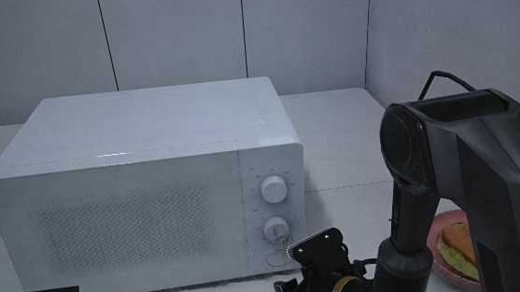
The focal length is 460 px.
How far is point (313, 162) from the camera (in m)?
1.146
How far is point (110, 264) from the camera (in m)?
0.727
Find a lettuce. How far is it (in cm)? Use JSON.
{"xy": [450, 257], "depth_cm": 78.7}
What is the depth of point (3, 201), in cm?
64.6
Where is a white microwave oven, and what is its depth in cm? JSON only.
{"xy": [178, 191], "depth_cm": 68.6}
